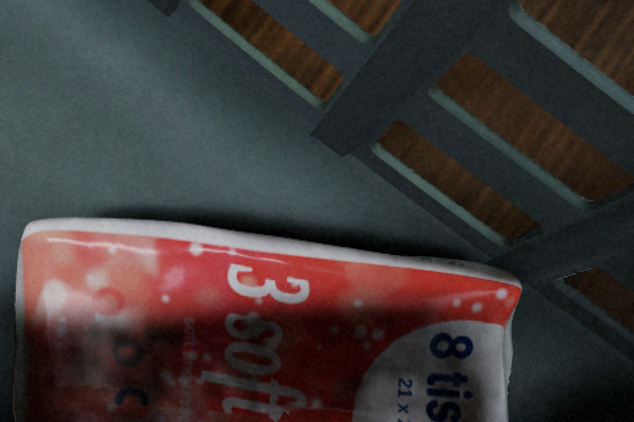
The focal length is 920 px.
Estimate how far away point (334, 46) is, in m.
0.125
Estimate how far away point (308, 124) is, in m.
0.148
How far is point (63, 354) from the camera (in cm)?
13.5
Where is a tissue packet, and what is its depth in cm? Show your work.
Position in the image: (290, 396)
Edge pixels: (13, 387), (508, 418)
Size in pixels = sqrt((508 - 13)^2 + (418 - 387)^2) = 496 px
Real size ≈ 7.4 cm
Depth = focal length * real size / size in pixels = 920 * 7.4 / 496 = 13.7 cm
